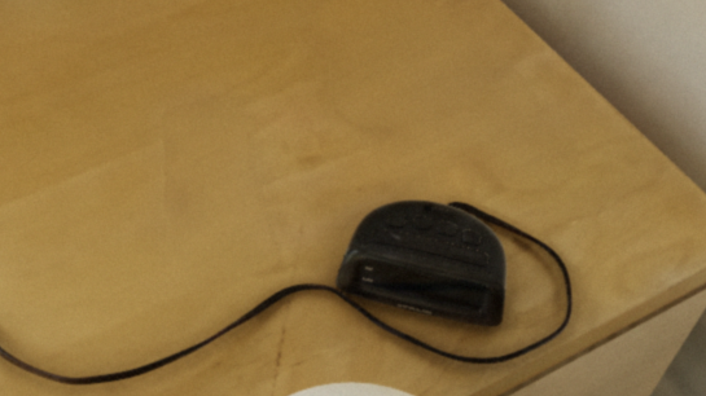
Estimate the camera's range to the black cord at (522, 351). Measure in mm. Tell me briefly. Estimated at 649 millimetres.
Guess how far the spot at pixel (267, 57) is from the lens. Measure in mm. Tell me briefly. The camera is 809 millimetres from the spot at pixel (267, 57).
How far off is the spot at pixel (658, 363) from whoever took this picture, in mm? Tell me briefly. Looks like 837 millimetres.
How far does the spot at pixel (605, 174) lie from the point of view of this shot, in mm? Tell me briefly. Approximately 762 millimetres.
The spot at pixel (158, 119) is how far from the camera, in mm? Tell me briefly. About 762 millimetres.
Please report the distance between the lens and the spot at pixel (62, 9). Measure in mm. Tell me briefly. I'd estimate 827 millimetres.
